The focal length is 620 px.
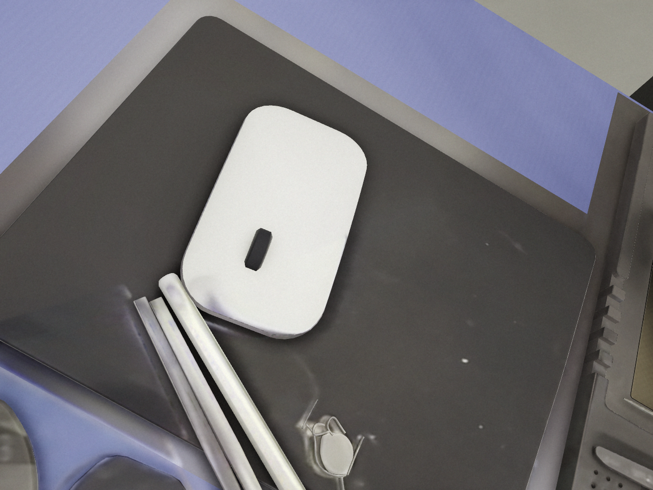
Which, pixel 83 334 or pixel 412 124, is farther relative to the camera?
pixel 412 124

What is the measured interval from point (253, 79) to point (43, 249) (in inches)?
4.96

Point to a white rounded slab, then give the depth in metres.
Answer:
(273,239), 0.240 metres

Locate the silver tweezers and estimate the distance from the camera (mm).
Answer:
(206, 412), 221 mm

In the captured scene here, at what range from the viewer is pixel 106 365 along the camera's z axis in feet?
0.722

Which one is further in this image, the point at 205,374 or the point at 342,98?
the point at 342,98

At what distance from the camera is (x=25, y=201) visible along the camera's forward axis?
0.241 meters

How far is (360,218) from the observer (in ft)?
0.923

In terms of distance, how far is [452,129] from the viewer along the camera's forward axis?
0.330m

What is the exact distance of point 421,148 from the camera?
311mm

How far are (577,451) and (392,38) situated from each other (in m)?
0.231

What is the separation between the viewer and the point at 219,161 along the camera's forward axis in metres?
0.271

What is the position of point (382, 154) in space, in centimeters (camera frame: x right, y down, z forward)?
(2.8, -4.4, 30.2)

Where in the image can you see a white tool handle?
(232, 382)

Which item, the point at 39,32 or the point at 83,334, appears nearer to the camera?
the point at 83,334

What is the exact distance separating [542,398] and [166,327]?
16.3cm

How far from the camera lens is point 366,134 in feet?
0.997

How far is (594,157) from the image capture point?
356 millimetres

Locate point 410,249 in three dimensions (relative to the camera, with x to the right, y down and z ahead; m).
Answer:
(0.039, 0.002, 0.283)

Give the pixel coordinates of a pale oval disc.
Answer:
[334,447]

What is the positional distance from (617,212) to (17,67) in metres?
0.308
